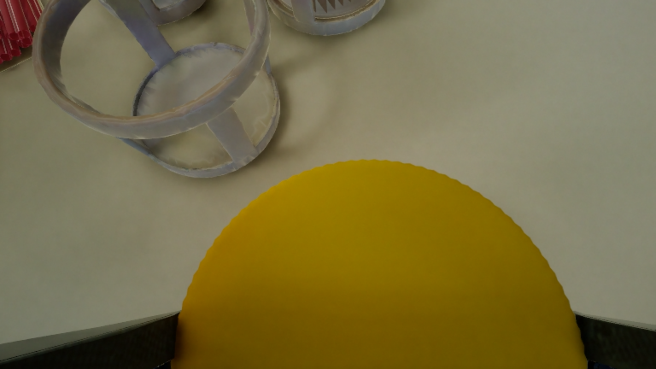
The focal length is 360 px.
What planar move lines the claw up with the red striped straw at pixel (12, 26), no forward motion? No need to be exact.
0.21 m left and 0.12 m up

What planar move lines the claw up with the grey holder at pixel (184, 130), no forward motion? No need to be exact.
0.07 m left and 0.05 m up

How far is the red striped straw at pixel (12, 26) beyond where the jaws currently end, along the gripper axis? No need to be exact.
approximately 0.15 m

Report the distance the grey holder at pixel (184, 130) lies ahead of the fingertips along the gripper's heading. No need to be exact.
approximately 0.06 m

